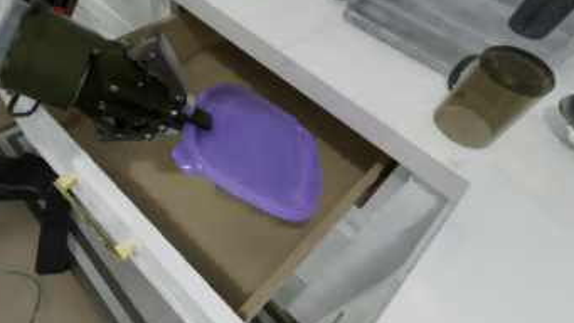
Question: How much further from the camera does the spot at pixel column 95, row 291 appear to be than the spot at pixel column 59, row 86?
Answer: 78.9 cm

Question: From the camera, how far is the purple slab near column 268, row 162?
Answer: 37.5 cm

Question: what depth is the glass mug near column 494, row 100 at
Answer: 36.5 cm

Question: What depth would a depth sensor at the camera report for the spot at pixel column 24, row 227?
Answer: 109.0 cm

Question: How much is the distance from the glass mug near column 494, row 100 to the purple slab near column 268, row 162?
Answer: 23.0 cm

